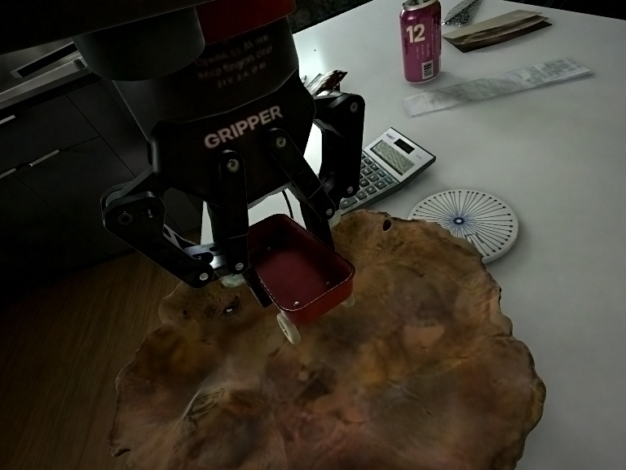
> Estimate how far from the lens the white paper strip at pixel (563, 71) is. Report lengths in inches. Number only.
18.2
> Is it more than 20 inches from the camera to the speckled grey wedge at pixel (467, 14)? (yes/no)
yes
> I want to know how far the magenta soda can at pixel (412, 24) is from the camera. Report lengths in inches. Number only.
19.9
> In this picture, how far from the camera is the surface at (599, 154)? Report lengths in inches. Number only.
13.4
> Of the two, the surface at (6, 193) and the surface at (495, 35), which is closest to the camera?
surface at (495, 35)
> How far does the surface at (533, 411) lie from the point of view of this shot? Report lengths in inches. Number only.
6.6
